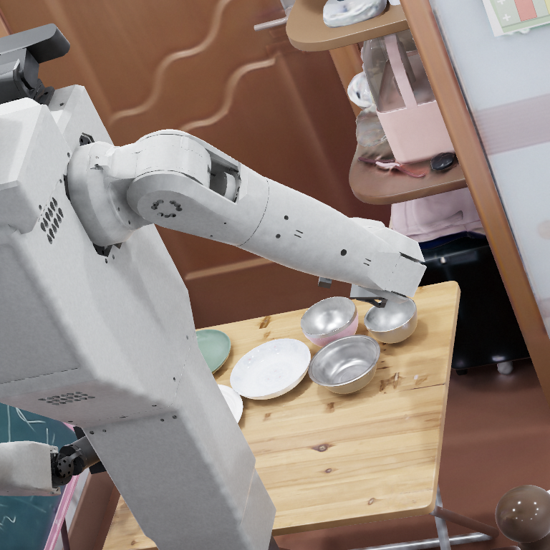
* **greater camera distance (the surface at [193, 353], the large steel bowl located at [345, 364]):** The large steel bowl located at [345, 364]
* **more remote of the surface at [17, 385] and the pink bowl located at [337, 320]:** The pink bowl located at [337, 320]
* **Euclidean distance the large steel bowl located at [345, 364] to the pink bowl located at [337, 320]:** 14 cm
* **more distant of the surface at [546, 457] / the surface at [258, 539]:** The surface at [546, 457]
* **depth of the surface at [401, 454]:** 302 cm
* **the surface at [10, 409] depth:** 351 cm
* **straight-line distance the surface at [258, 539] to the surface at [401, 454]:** 40 cm
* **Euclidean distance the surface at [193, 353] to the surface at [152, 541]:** 62 cm
